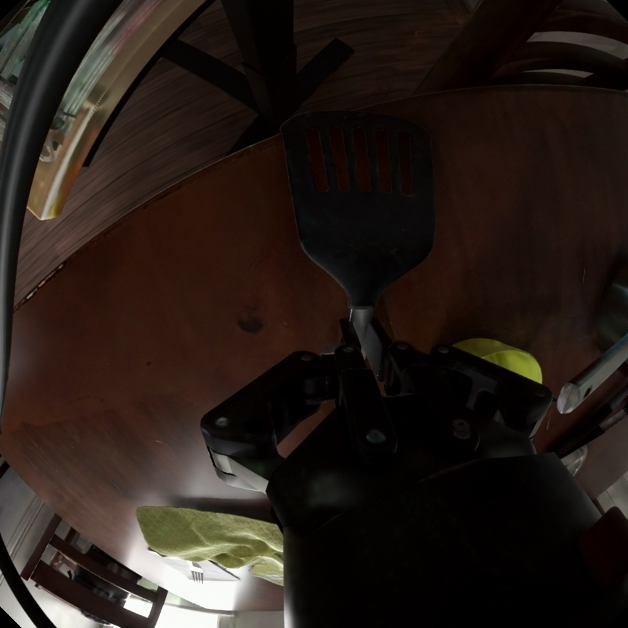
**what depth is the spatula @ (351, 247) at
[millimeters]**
131

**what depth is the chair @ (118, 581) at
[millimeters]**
464

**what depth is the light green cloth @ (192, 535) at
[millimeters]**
291

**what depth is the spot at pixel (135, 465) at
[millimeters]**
279

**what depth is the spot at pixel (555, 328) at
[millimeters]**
230

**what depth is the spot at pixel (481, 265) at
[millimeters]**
205

